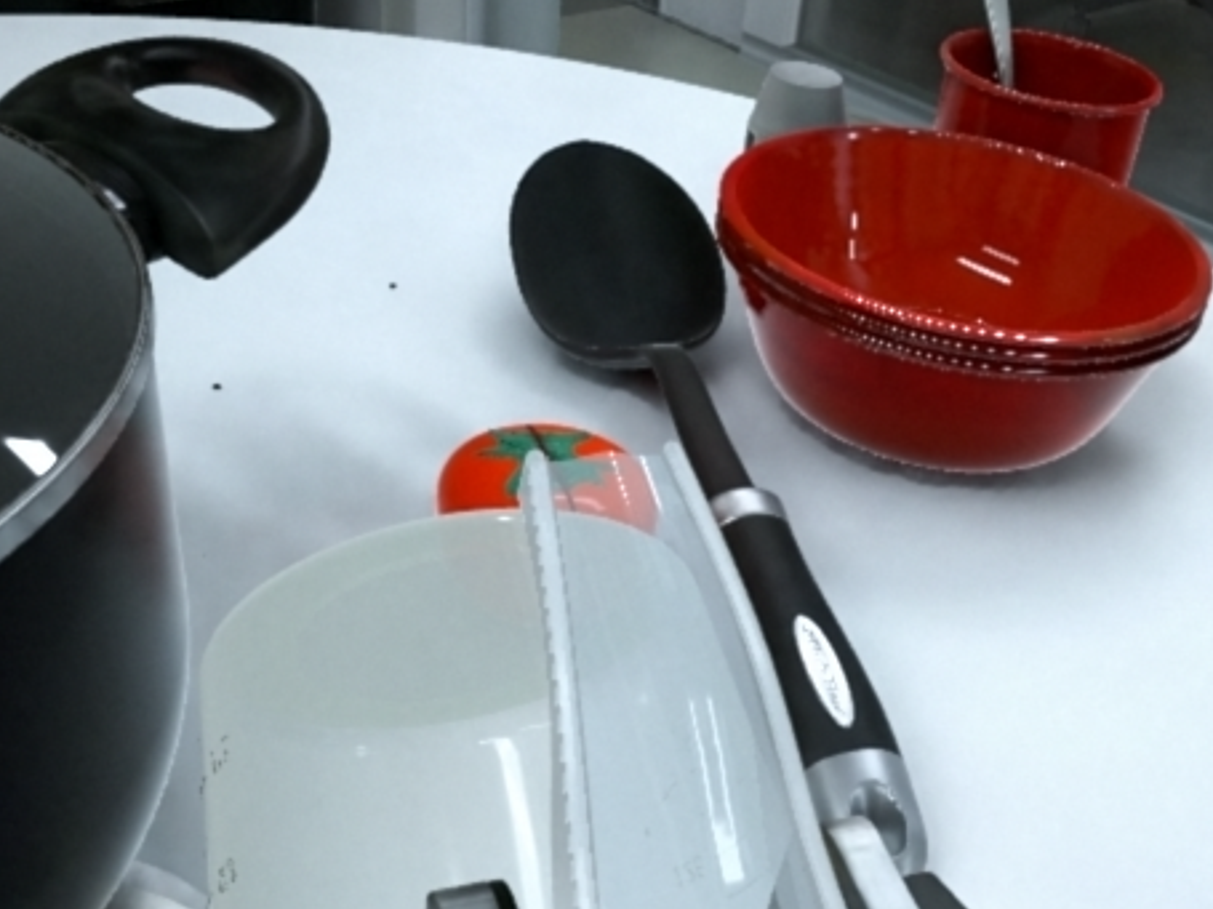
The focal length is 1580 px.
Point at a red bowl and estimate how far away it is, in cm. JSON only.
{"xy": [827, 227], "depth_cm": 56.8}
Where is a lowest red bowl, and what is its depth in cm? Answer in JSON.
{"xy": [873, 398], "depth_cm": 48.3}
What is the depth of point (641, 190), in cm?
57.6
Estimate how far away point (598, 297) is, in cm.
56.5
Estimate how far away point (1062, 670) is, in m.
0.45
